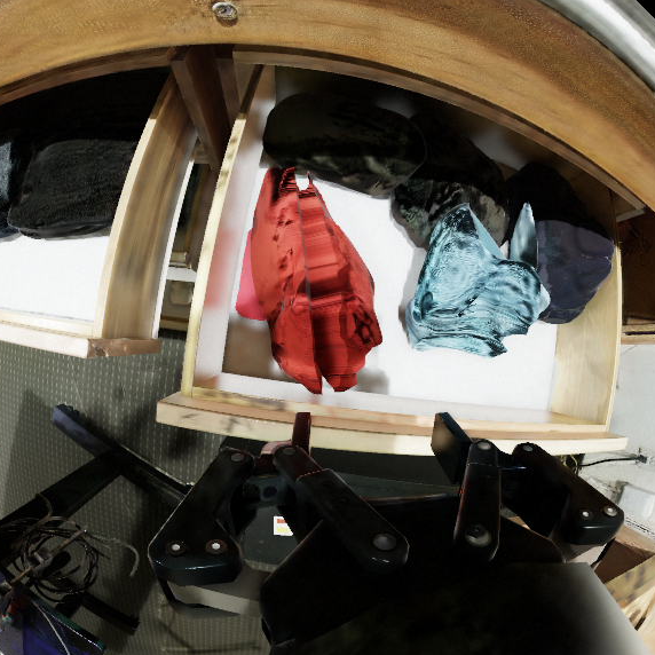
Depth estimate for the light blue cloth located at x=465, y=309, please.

about 39.2 cm

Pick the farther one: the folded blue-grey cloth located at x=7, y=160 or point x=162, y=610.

point x=162, y=610

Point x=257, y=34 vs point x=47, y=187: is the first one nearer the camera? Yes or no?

yes

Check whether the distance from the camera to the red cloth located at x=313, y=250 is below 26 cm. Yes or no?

no

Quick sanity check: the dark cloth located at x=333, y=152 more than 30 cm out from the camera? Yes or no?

yes

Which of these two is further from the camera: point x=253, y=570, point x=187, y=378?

point x=187, y=378

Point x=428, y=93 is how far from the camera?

about 28.8 cm

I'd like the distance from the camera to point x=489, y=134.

about 44.7 cm

